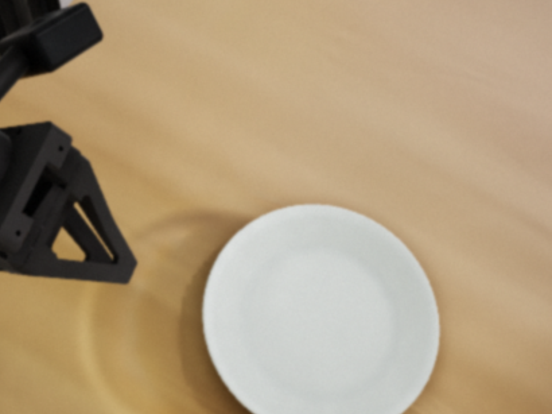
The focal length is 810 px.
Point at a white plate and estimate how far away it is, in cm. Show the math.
Position in the image: (350, 286)
Edge pixels: (203, 314), (437, 314)
Size in the image = 437 - 203 = 234 px
Real size: about 15.1 cm
Distance from the camera = focal length * real size / size in the image = 810 * 15.1 / 234 = 52.3 cm
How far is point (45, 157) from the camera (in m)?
0.378
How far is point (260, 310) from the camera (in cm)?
53.4
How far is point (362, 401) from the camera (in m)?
0.510
